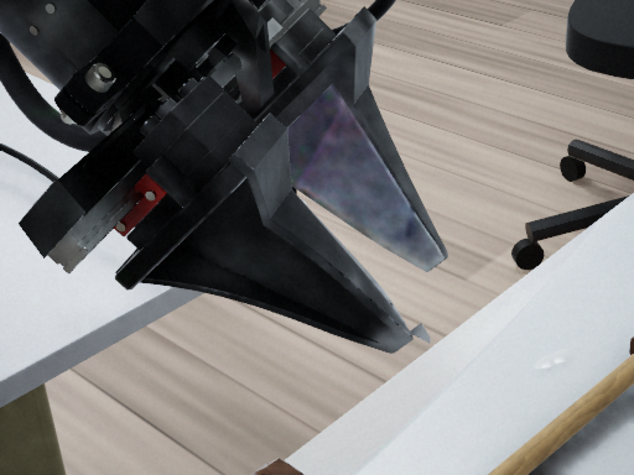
<question>If I'm looking through this camera, how far away is point (x=182, y=278)?
[1] 28.6 centimetres
[2] 67.6 centimetres
[3] 18.6 centimetres
[4] 44.0 centimetres</question>
<answer>[1] 28.6 centimetres</answer>
<question>Is point (x=8, y=304) out past 45 centimetres from the camera?
[1] Yes
[2] No</question>
<answer>[1] Yes</answer>
<question>Need the camera-distance difference: the wooden rod near (x=598, y=397) minus point (x=242, y=222).
[1] 79.5 centimetres
[2] 47.0 centimetres
[3] 16.4 centimetres
[4] 27.8 centimetres</question>
<answer>[3] 16.4 centimetres</answer>
<question>Estimate, in the real 3D scene, the distance from the wooden rod near (x=598, y=397) to point (x=279, y=299).
[1] 20.7 centimetres
[2] 34.9 centimetres</question>
<answer>[1] 20.7 centimetres</answer>
<question>Depth of point (x=203, y=31) from the viewer?
[1] 39.5 centimetres
[2] 18.0 centimetres
[3] 26.7 centimetres
[4] 58.7 centimetres</question>
<answer>[3] 26.7 centimetres</answer>
<question>Can you tell how far point (x=408, y=462) is from the camera?
[1] 30.3 centimetres
[2] 20.8 centimetres
[3] 44.1 centimetres</question>
<answer>[3] 44.1 centimetres</answer>
<question>Is point (x=47, y=109) less than 15 centimetres out from the lens?
[1] Yes
[2] No</question>
<answer>[2] No</answer>
<question>Tell me how far into the scene point (x=279, y=299) sits, measured from the camera.
[1] 14.8 centimetres
[2] 20.9 centimetres
[3] 29.5 centimetres
[4] 10.5 centimetres</question>
<answer>[3] 29.5 centimetres</answer>
